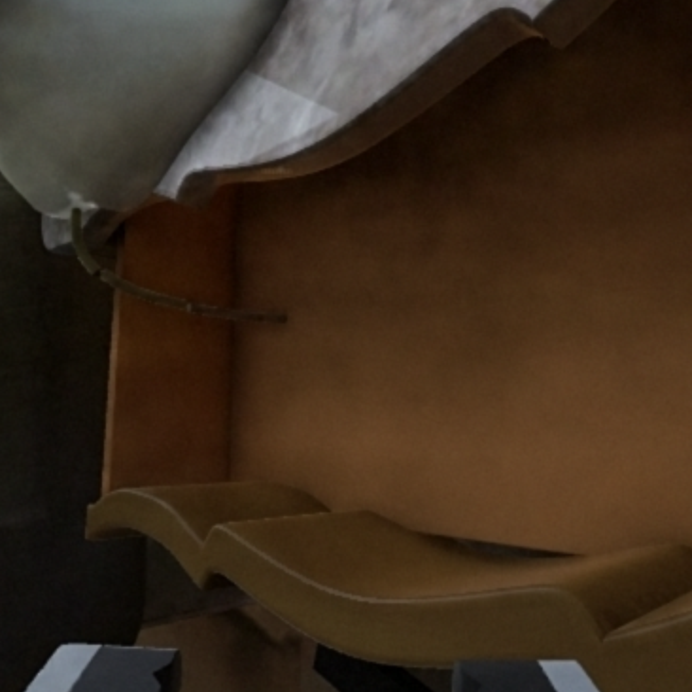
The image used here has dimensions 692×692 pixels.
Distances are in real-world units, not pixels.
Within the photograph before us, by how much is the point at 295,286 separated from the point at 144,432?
0.13 m

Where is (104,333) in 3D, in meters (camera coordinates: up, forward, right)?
(0.010, 0.464, -0.181)

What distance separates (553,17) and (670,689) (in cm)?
16.5

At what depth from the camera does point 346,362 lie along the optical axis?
0.36m

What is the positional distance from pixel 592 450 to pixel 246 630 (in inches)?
37.65

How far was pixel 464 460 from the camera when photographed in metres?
0.31

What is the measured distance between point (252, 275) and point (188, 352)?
0.07m

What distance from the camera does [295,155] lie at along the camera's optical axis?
232 millimetres

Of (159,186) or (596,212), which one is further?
(159,186)

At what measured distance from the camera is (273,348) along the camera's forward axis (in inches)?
16.18

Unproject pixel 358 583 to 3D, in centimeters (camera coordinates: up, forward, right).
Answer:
(-8.5, 23.7, 0.4)

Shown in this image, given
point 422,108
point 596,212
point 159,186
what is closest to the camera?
point 422,108

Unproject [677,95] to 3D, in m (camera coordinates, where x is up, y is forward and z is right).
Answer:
(0.099, 0.252, 0.129)

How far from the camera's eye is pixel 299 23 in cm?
23.6

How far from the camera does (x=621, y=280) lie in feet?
0.86

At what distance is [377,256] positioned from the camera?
0.35 m

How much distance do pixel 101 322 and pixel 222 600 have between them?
0.36 meters

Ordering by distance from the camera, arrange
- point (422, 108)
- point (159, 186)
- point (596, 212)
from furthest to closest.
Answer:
1. point (159, 186)
2. point (596, 212)
3. point (422, 108)

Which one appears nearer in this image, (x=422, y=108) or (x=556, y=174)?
(x=422, y=108)

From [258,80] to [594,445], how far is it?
0.20 m

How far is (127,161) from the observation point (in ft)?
0.94

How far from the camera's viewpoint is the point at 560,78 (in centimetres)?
28.7
